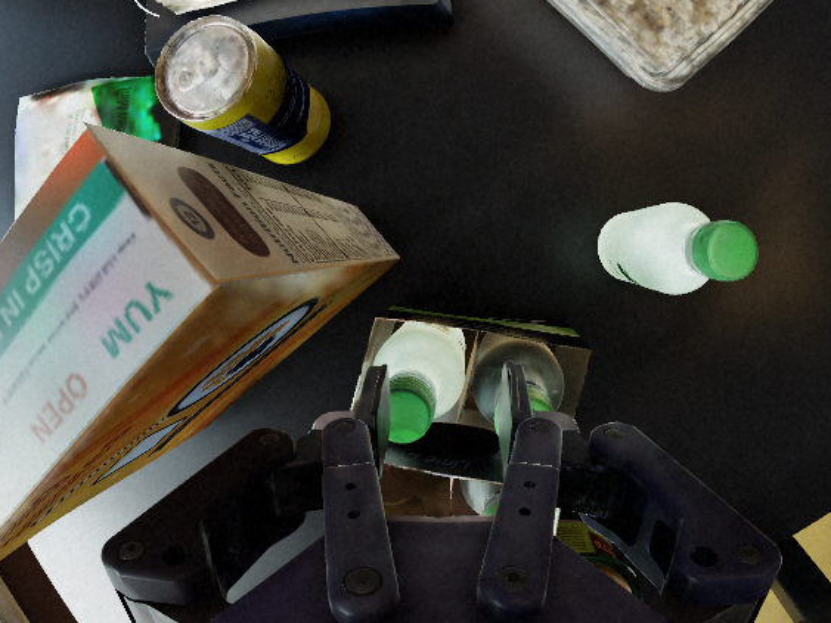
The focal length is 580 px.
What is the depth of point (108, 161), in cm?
10.4
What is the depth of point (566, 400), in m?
0.307
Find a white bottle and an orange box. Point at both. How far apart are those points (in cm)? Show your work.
White bottle: pixel (647, 247), depth ≈ 27.8 cm
Orange box: pixel (241, 259), depth ≈ 12.4 cm
Difference across the image ≈ 14.9 cm
Depth difference = 27.8 − 12.4 = 15.4 cm
Distance = √(difference across the image² + depth difference²) = √(14.9² + 15.4²) = 21.4 cm
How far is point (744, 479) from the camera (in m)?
0.397
